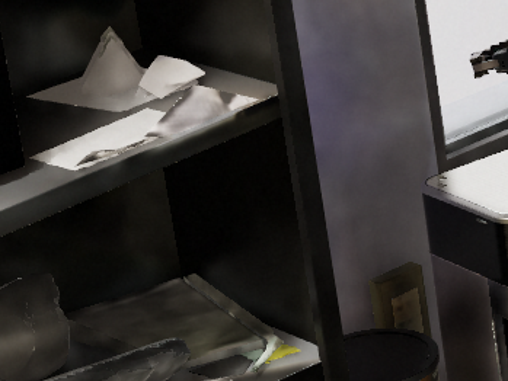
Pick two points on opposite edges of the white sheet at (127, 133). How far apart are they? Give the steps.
Actual span ≈ 20.8 cm
Edge pixels: (53, 165), (228, 92)
Apparent span = sqrt((228 - 53)^2 + (165 - 92)^2) = 190 px
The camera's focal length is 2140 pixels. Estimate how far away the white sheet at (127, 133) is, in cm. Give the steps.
Distance = focal length * actual span / apparent span = 2140 * 20.8 / 190 = 234.3 cm
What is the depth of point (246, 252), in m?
2.491
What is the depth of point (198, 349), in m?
2.420
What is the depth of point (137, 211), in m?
2.577
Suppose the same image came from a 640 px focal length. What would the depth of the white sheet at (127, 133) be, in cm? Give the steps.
Distance = focal length * actual span / apparent span = 640 * 20.8 / 190 = 70.1 cm
